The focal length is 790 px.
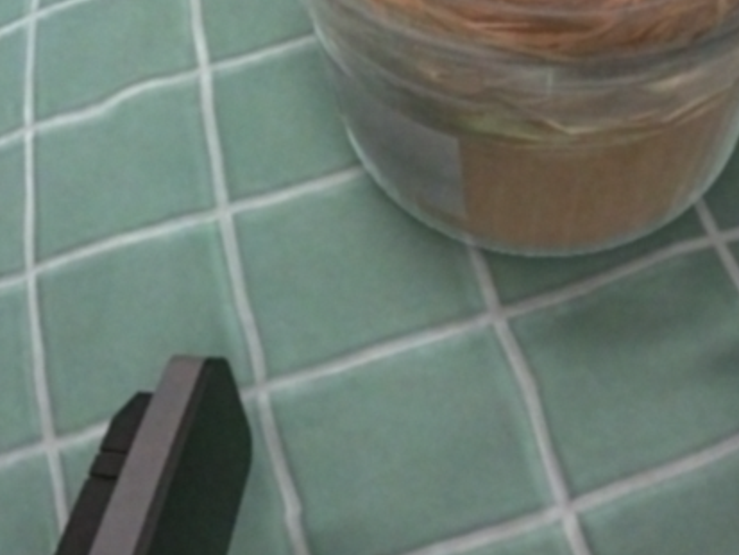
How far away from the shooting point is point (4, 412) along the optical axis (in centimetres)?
15.2

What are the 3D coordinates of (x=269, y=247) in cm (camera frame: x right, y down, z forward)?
(-2.0, -0.6, 15.6)

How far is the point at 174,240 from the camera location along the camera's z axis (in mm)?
160

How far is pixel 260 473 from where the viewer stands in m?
0.140

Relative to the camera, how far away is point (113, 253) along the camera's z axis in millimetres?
161

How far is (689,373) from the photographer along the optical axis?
0.134m

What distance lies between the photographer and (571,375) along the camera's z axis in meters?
0.138

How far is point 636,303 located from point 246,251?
76mm

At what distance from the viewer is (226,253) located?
15.7 cm

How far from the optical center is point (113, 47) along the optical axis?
18.3cm

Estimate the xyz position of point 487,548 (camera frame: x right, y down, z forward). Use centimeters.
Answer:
(1.9, 4.7, 12.9)

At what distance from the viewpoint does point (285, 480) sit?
0.138 metres

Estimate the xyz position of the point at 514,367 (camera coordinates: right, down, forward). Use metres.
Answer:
(0.026, 0.017, 0.140)
